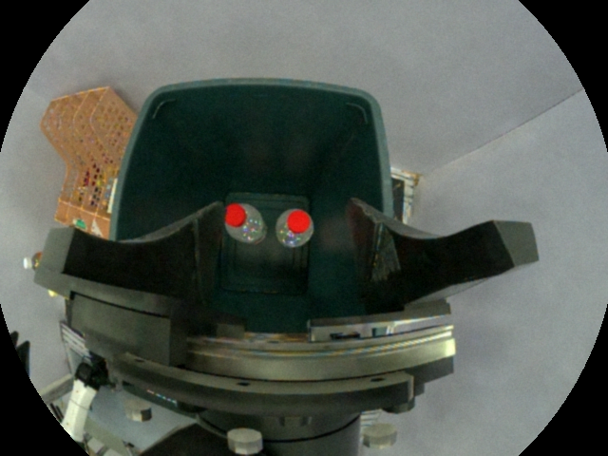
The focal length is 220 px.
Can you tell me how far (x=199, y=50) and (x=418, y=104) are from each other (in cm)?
39.9

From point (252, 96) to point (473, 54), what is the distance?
1.022ft

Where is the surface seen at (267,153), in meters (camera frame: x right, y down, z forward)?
(-0.057, -0.117, 0.322)

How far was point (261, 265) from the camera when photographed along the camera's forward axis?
504mm

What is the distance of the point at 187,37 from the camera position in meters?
0.211

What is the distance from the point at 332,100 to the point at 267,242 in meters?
0.372

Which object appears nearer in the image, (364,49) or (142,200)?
(142,200)

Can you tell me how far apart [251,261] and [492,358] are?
1.856 feet

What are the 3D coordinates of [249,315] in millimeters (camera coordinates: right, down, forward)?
(-90, 145, 328)

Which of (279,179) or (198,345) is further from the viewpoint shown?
(279,179)

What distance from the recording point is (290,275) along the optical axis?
0.509 meters

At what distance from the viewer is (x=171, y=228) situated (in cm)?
9.0

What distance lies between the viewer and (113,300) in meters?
0.025

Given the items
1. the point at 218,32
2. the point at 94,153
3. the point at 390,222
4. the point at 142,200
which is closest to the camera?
the point at 390,222

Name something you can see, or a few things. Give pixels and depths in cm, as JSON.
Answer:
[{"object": "plastic bottle", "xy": [255, 234], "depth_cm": 35.0}, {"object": "light orange file organizer", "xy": [97, 109], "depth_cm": 23.6}]

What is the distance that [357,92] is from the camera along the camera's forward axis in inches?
7.63

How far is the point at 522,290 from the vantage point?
21.2 cm

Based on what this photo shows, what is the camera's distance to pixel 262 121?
0.243 m
